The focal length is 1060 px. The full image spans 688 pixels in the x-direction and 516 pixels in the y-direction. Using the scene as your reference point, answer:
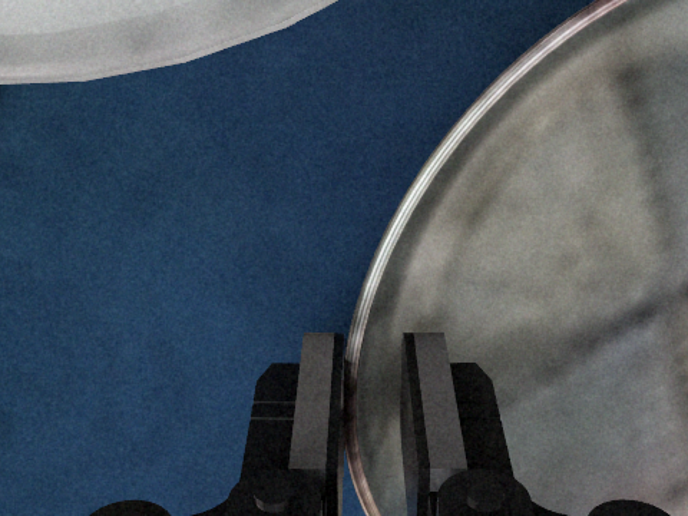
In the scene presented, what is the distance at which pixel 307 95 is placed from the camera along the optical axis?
0.698ft

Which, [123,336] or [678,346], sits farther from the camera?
[123,336]

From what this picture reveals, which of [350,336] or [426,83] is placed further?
[426,83]

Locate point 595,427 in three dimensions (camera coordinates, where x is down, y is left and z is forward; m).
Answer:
(0.034, -0.050, 0.209)

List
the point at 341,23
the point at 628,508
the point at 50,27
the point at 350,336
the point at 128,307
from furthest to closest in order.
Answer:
1. the point at 128,307
2. the point at 341,23
3. the point at 350,336
4. the point at 628,508
5. the point at 50,27

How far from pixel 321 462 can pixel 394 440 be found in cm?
4.7

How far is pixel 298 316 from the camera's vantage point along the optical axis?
236 mm

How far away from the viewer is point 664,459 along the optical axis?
0.722 feet

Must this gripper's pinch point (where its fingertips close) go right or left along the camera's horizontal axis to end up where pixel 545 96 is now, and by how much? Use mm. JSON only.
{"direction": "right", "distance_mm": 27}

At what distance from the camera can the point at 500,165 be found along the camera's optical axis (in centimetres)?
17.3

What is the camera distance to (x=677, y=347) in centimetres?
20.6

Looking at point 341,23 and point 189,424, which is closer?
point 341,23

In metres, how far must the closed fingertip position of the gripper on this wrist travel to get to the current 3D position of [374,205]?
0.060

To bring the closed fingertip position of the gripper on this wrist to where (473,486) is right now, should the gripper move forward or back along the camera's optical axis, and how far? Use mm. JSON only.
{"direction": "back", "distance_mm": 38}

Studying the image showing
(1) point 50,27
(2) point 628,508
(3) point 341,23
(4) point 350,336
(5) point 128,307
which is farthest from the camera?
(5) point 128,307

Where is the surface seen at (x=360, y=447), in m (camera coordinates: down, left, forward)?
(0.031, -0.003, 0.176)

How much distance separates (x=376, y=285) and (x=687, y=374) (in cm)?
8.3

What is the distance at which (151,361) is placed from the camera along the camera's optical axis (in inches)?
9.64

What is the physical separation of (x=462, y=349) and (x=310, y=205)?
52 millimetres

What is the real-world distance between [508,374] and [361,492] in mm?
36

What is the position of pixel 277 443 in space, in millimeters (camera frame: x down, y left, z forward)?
(27, 10, 154)

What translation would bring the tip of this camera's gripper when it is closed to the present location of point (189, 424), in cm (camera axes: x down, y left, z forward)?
(1.6, 4.1, 7.8)

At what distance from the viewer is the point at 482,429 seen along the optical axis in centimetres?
15.6

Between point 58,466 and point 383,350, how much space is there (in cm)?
11.8

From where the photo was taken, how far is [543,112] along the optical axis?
0.170 meters

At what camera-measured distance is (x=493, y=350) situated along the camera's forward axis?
191 mm
